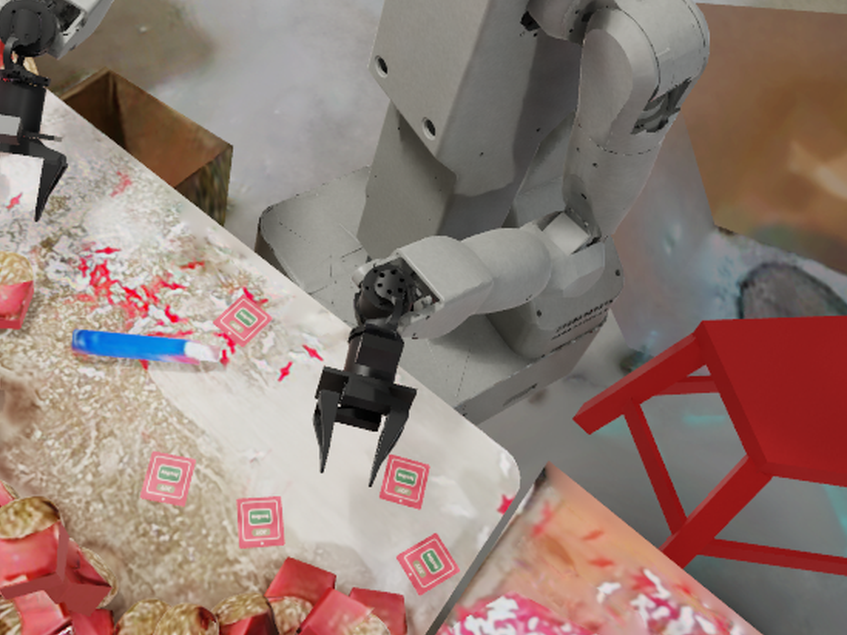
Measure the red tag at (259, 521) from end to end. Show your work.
Real size: about 5.4 cm
Endpoints: (258, 498), (262, 546)
Size in pixels = sqrt((262 - 258)^2 + (546 - 498)^2) = 48 px
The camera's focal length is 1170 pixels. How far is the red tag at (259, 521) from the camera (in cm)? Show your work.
Depth = focal length * real size / size in pixels = 1170 * 5.4 / 48 = 131.6 cm
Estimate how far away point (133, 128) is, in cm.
217.2
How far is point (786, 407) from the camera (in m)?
1.847
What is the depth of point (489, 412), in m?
2.152
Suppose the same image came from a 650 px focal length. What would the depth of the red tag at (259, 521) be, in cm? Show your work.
Depth = focal length * real size / size in pixels = 650 * 5.4 / 48 = 73.1 cm
